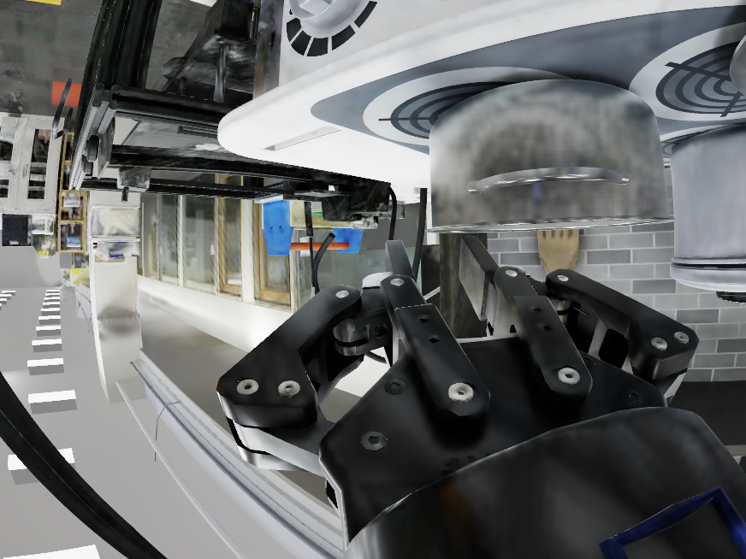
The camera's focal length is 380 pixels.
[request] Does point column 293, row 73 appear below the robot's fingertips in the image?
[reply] No.
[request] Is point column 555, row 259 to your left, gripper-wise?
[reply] No.
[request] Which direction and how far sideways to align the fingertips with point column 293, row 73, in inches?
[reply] Something like 2.6 inches to the left.
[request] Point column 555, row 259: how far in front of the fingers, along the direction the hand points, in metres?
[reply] Roughly 0.137 metres.
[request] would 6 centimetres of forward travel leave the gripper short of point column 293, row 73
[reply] No.
